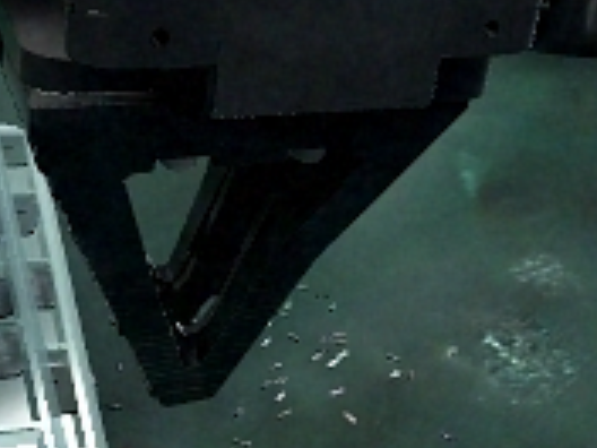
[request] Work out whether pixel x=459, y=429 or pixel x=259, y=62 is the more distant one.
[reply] pixel x=459, y=429
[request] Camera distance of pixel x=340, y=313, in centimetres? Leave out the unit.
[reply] 28.7
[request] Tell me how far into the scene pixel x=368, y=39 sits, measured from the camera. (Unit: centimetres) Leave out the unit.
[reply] 14.8
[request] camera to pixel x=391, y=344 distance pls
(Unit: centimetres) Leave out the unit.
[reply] 27.8
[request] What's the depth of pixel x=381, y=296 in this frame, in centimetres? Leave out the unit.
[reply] 29.6
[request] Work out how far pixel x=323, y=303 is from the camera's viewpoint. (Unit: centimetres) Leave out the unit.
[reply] 29.1
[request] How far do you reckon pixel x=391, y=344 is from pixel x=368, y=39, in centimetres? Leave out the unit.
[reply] 14.1
